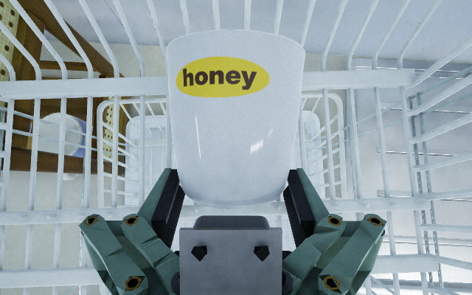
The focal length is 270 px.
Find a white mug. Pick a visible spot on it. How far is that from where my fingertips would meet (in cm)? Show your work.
Where the fingertips would meet: at (234, 174), depth ~ 19.6 cm
White mug: at (228, 147), depth ~ 13.8 cm
Forward = object depth - fingertip depth = 13.8 - 19.6 = -5.8 cm
Right of the fingertips ~ -0.2 cm
Down from the fingertips ~ -2.0 cm
Distance = sqrt(forward**2 + right**2 + down**2) = sqrt((-5.8)**2 + (-0.2)**2 + (-2.0)**2) = 6.1 cm
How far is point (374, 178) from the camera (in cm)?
57.3
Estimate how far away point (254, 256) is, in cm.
7.1
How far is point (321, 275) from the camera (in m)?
0.103
